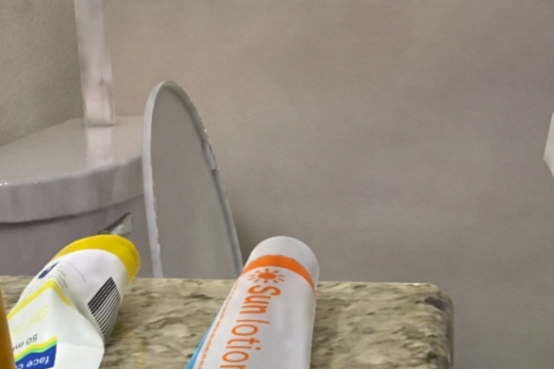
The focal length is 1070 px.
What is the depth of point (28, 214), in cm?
107.4
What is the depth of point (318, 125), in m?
1.652
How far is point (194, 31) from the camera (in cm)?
164.9
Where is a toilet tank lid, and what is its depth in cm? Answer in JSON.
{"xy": [98, 161], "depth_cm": 113.4}
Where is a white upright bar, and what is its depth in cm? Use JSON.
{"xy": [94, 58], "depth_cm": 137.5}
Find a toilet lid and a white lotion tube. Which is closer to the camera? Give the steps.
Toilet lid: at (200, 210), depth ≈ 134.8 cm
White lotion tube: at (56, 344), depth ≈ 40.8 cm
Depths: 40.8 < 134.8
Answer: white lotion tube
